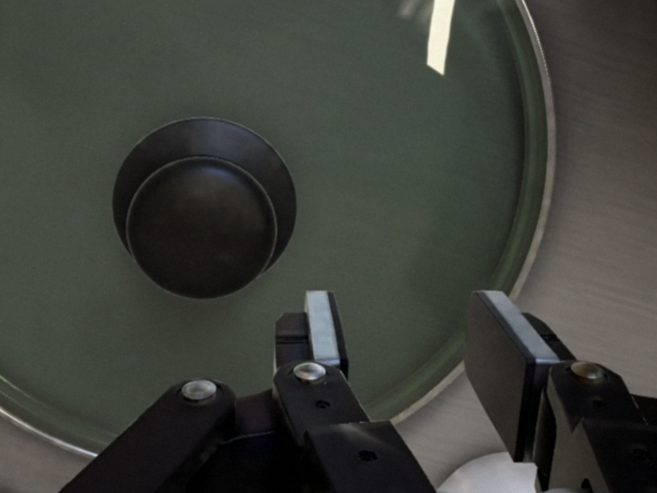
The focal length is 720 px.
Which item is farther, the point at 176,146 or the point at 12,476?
the point at 12,476

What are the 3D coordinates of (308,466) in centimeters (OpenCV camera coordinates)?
(-0.3, 3.0, 9.9)

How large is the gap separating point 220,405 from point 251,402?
0.039 ft

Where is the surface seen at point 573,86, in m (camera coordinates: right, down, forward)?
(0.090, -0.059, 0.271)

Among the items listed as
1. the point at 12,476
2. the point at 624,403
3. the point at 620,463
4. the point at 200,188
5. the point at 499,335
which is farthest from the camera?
the point at 12,476

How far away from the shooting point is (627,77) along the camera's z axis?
0.272m

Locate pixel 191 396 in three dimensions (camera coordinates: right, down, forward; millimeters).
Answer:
(-22, 24, 113)

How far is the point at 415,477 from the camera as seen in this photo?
9.1cm

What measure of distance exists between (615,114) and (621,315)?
8.4 cm

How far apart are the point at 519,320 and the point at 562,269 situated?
15.6 cm

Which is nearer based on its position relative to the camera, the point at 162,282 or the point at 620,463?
the point at 620,463

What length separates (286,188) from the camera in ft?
0.761

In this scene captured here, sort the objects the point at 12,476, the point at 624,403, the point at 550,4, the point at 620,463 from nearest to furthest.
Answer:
the point at 620,463
the point at 624,403
the point at 550,4
the point at 12,476

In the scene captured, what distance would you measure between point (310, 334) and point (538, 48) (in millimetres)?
150

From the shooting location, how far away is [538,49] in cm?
24.4

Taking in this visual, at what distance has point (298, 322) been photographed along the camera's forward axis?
0.155 meters

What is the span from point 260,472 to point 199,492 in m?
0.010

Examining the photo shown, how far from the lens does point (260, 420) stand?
0.388ft

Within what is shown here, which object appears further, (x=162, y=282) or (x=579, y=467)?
(x=162, y=282)

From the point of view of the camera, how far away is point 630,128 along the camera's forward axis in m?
0.279

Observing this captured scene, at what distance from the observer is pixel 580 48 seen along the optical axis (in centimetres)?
26.7

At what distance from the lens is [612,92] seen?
27.4 cm

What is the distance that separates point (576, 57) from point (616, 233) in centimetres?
7.2
